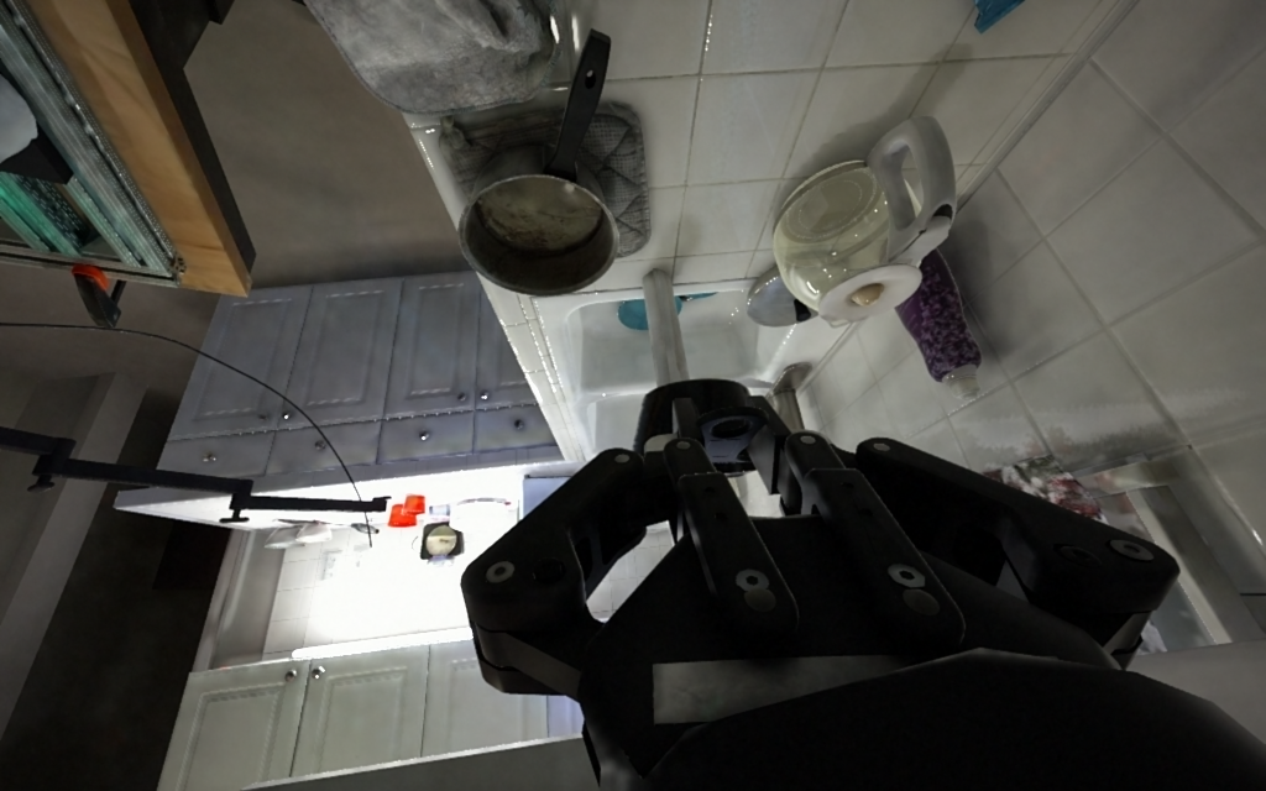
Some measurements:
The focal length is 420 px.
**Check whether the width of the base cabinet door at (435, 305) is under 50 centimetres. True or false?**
True.

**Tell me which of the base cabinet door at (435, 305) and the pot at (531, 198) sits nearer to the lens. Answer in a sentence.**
The pot is nearer the lens.

